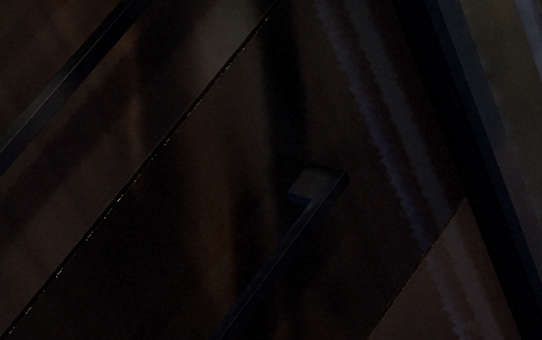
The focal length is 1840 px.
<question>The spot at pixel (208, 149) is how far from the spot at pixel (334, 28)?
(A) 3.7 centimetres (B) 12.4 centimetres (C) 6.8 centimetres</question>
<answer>B</answer>
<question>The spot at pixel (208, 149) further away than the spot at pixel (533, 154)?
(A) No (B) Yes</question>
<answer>A</answer>
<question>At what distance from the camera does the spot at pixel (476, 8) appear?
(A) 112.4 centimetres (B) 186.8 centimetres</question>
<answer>A</answer>
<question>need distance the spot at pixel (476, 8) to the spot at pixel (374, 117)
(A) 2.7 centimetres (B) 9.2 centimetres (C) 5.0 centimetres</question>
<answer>B</answer>
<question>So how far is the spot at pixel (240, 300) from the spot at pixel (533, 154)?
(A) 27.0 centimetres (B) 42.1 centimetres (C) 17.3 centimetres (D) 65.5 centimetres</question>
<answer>A</answer>
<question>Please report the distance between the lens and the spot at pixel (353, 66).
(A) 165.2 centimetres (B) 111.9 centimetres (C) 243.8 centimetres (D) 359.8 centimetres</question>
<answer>B</answer>
